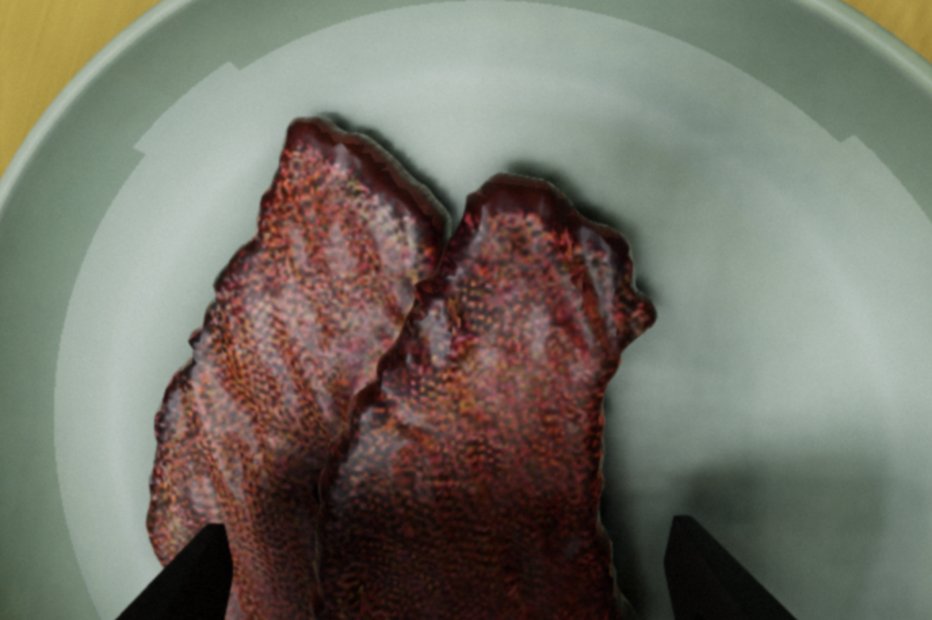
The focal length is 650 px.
In the pointing direction, the distance still to close between the jaws and the spot at pixel (561, 286) is 0.7 inches.
Centering the claw on the spot at pixel (679, 104) means moving it 1.7 inches to the right and 2.9 inches up.
In the wrist camera view, aligning the jaws with the spot at pixel (561, 286) takes a move of 0.8 inches to the right and 1.8 inches up.
From the look of it, the spot at pixel (679, 104) is 4.7 inches from the camera.
